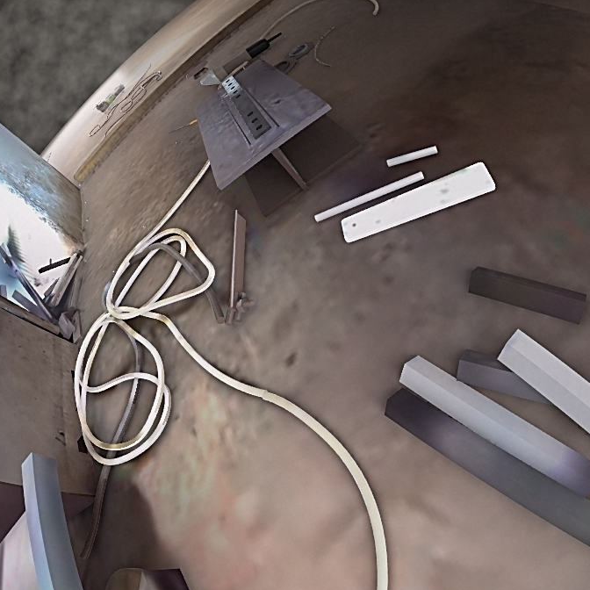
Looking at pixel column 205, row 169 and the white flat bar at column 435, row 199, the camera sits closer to the white flat bar at column 435, row 199.
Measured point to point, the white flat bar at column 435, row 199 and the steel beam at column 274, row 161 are 32 cm apart.
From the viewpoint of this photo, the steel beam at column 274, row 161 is 63 cm away.
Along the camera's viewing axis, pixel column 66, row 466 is 47 cm out.
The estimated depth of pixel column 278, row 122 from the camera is 51 cm.
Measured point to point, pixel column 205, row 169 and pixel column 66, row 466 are 65 cm apart.
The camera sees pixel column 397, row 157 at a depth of 48 cm.
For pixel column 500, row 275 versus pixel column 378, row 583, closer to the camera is pixel column 378, row 583.
